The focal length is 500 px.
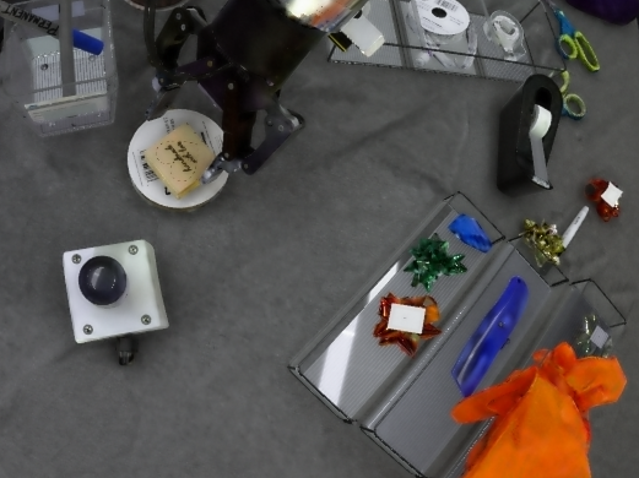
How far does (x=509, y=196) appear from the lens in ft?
1.89

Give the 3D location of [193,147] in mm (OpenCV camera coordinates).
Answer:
(-114, -80, 435)

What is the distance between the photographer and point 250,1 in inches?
11.86

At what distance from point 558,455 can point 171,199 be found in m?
0.41

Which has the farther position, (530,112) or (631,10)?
(631,10)

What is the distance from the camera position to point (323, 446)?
1.460 feet

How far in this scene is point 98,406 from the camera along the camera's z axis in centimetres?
40.0

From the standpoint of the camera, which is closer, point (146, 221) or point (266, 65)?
point (266, 65)

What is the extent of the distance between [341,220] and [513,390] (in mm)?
236

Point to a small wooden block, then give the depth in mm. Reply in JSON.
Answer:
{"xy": [191, 161], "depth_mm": 432}

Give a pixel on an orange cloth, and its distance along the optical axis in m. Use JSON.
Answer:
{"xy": [528, 433], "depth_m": 0.369}

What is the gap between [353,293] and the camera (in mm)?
491

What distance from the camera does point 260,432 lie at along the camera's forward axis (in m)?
0.43

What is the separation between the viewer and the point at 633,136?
68.1 centimetres

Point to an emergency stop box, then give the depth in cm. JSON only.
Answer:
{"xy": [96, 275], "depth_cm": 32.8}

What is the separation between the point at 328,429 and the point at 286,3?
0.37 meters

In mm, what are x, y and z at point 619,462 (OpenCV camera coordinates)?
(380, 304, 526)

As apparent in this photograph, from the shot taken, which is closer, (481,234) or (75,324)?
(75,324)

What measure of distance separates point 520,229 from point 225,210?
34.4 centimetres

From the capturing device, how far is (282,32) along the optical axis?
0.31 metres
